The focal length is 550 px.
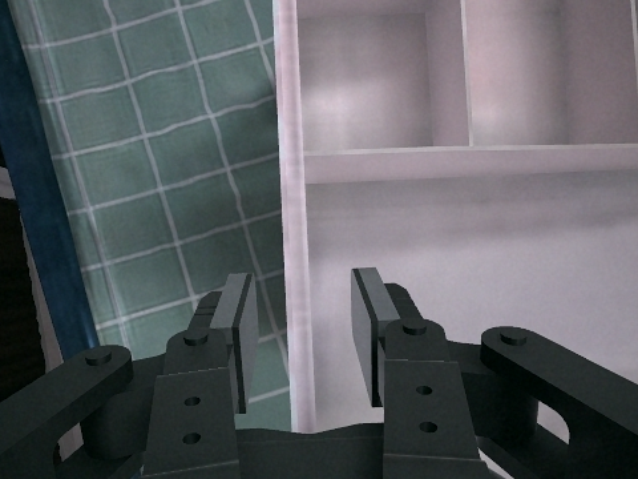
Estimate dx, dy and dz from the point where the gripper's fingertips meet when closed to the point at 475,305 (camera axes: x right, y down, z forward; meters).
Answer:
(0.056, 0.002, 0.033)

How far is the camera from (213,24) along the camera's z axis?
1.241 feet

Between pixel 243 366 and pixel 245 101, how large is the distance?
11.12 inches

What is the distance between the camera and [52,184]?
372 mm

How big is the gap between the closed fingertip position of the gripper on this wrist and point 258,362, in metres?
0.23

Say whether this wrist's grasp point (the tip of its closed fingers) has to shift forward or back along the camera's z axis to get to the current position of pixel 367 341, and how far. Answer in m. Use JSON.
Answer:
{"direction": "back", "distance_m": 0.024}

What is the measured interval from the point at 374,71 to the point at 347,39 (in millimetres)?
14

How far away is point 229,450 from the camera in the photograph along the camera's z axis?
7.2 centimetres

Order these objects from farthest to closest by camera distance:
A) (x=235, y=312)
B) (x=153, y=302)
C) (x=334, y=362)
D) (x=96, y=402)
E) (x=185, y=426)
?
(x=153, y=302)
(x=334, y=362)
(x=235, y=312)
(x=96, y=402)
(x=185, y=426)

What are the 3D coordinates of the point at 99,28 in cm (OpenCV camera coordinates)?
(-15.2, -14.6, 37.5)

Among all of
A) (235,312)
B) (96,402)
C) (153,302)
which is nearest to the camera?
(96,402)

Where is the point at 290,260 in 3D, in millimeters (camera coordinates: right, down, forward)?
(-7, 5, 132)

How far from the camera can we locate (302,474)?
0.08 metres

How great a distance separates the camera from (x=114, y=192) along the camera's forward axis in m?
0.37

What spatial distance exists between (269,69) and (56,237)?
18.6cm

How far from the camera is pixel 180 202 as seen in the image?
14.64 inches

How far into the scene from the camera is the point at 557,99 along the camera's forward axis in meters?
0.19

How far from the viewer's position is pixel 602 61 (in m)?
0.17

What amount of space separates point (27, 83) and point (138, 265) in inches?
5.90

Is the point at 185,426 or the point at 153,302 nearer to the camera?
the point at 185,426

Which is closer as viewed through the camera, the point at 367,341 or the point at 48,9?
the point at 367,341

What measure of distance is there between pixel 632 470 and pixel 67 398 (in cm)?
9.0

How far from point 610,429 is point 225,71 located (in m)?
0.34

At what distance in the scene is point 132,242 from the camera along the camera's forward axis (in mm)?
367

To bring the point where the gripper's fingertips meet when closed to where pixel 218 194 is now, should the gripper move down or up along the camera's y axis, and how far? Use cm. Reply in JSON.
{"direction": "up", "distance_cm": 5.0}

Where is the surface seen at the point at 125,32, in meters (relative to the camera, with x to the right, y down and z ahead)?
(-0.134, -0.143, 0.376)

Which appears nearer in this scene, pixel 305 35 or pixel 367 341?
pixel 367 341
